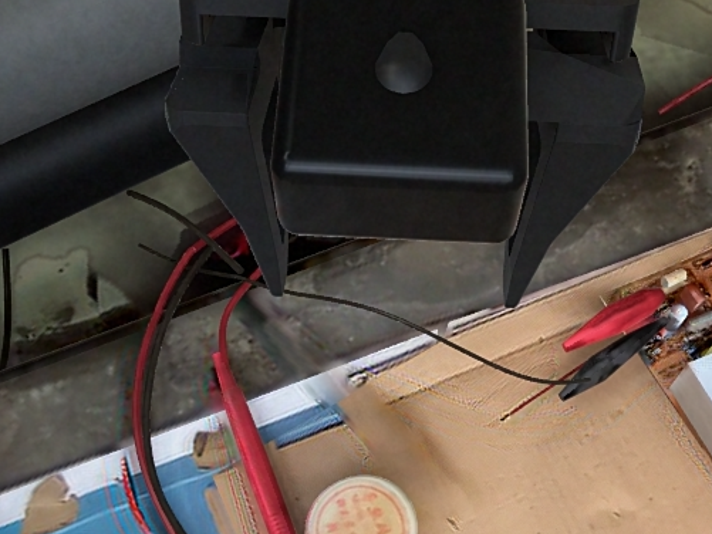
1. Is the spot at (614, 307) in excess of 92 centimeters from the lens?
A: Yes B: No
B
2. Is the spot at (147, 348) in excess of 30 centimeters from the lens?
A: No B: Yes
B
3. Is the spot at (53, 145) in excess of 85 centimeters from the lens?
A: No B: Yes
A
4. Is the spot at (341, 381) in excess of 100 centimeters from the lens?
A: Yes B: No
B
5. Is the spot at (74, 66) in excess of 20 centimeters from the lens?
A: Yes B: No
A
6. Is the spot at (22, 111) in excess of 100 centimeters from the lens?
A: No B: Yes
A
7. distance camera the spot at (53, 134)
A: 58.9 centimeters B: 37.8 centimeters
A
